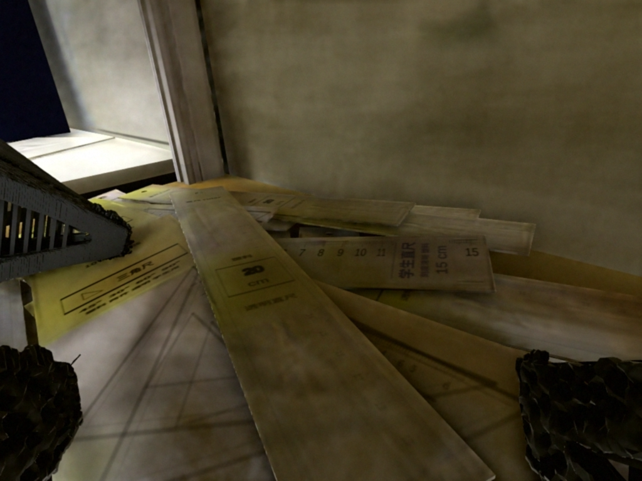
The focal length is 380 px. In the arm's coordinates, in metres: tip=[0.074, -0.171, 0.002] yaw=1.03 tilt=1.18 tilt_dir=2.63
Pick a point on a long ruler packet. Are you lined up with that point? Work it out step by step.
Long ruler packet: pixel (277, 346)
Going straight down, the gripper lands at: (299, 424)
Offset right in the picture ≈ -0.007 m
Offset up in the picture ≈ 0.027 m
Picture right, in the arm's axes = (cos(yaw), sin(yaw)) = (cos(1.03), sin(1.03)) = (0.515, 0.857)
Picture up, in the arm's axes = (-sin(yaw), cos(yaw)) = (-0.857, 0.515)
Move = offset right × picture right + offset up × picture up = -0.007 × (0.515, 0.857) + 0.027 × (-0.857, 0.515) = (-0.027, 0.008) m
Target = tip + move = (0.074, -0.171) + (-0.027, 0.008) = (0.047, -0.163) m
Length of the move = √((-0.027)² + 0.008²) = 0.028 m
Lined up (within 0.02 m)? 0.028 ≥ 0.02, so no
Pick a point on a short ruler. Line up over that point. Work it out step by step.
Short ruler: pixel (373, 262)
Going straight down, the gripper lands at: (299, 424)
Offset right in the picture ≈ 0.029 m
Offset up in the picture ≈ 0.092 m
Picture right, in the arm's axes = (cos(yaw), sin(yaw)) = (cos(1.03), sin(1.03)) = (0.515, 0.857)
Picture up, in the arm's axes = (-sin(yaw), cos(yaw)) = (-0.857, 0.515)
Move = offset right × picture right + offset up × picture up = 0.029 × (0.515, 0.857) + 0.092 × (-0.857, 0.515) = (-0.064, 0.072) m
Target = tip + move = (0.074, -0.171) + (-0.064, 0.072) = (0.010, -0.099) m
Length of the move = √((-0.064)² + 0.072²) = 0.096 m
Lined up before the move (within 0.02 m)? 0.096 ≥ 0.02, so no
